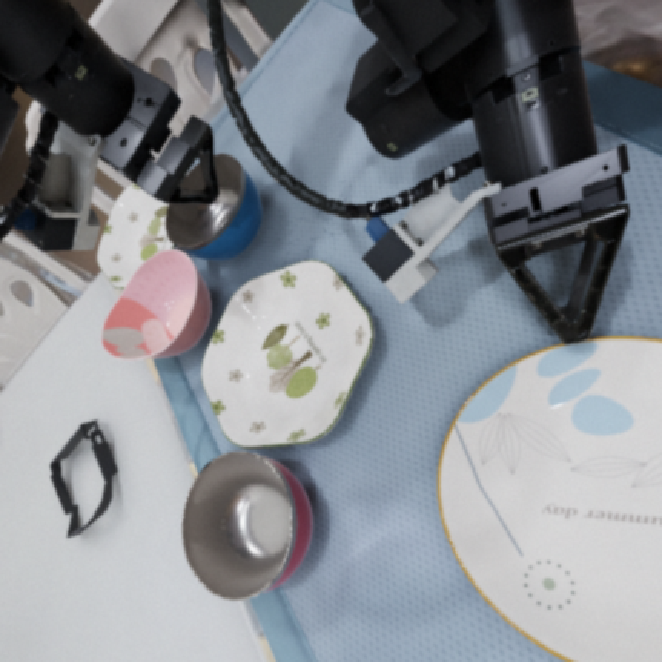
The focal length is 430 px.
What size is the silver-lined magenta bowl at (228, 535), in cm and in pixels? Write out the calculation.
Physical size ≈ 11.8 cm
Opposite edges: (247, 451), (247, 599)
Size in the image = 599 − 451 = 148 px
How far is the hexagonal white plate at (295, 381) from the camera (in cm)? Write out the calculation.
Physical size ≈ 19.6 cm
Opposite edges: (242, 448), (329, 264)
Size in the image = √((329 − 242)² + (448 − 264)²) = 204 px
Distance = focal length × physical size / size in the image = 430 × 19.6 / 204 = 41.3 cm
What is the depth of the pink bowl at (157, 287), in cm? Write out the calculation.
Physical size ≈ 13.4 cm
Opposite edges: (132, 360), (193, 264)
Size in the image = √((193 − 132)² + (360 − 264)²) = 114 px
Distance = focal length × physical size / size in the image = 430 × 13.4 / 114 = 50.5 cm
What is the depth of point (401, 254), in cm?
29.6
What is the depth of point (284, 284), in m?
0.451
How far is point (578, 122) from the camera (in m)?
0.230
